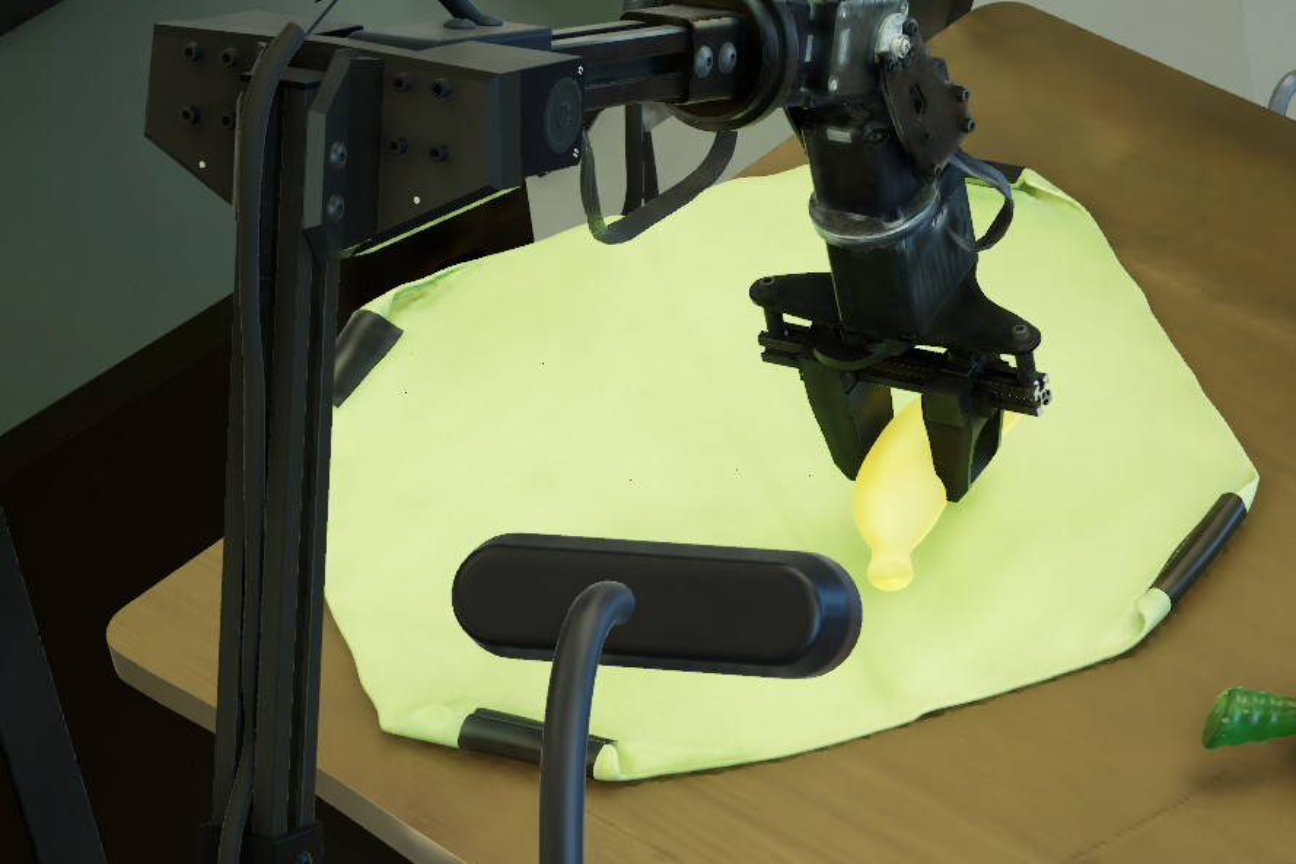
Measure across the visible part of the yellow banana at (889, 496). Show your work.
Actual size ≈ 2.9 cm
Opposite edges: (852, 505), (943, 484)
Size in the image = sqrt((943 - 852)^2 + (505 - 484)^2) = 93 px
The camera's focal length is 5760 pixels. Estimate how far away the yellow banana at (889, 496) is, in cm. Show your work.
Depth = focal length * actual size / size in the image = 5760 * 2.9 / 93 = 179.6 cm
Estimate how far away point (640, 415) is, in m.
1.94
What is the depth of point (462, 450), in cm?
193.9
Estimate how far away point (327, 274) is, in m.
1.50
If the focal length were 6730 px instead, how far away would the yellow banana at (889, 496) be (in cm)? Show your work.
Depth = focal length * actual size / size in the image = 6730 * 2.9 / 93 = 209.9 cm
